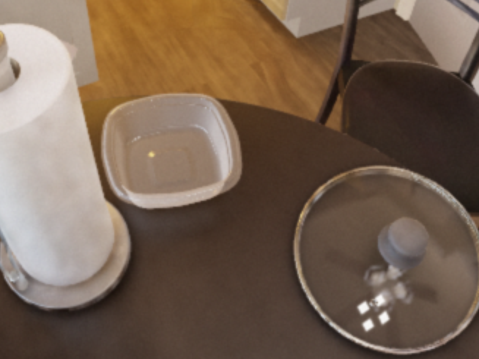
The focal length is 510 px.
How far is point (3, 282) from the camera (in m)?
0.581
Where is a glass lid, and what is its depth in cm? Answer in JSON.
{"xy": [407, 264], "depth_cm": 56.1}
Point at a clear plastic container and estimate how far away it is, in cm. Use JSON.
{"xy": [157, 172], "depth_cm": 68.9}
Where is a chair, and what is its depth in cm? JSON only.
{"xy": [412, 119], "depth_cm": 111.5}
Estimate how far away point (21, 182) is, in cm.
40.2
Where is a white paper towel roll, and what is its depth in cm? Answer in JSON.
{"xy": [22, 178], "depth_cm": 39.9}
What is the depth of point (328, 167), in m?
0.699
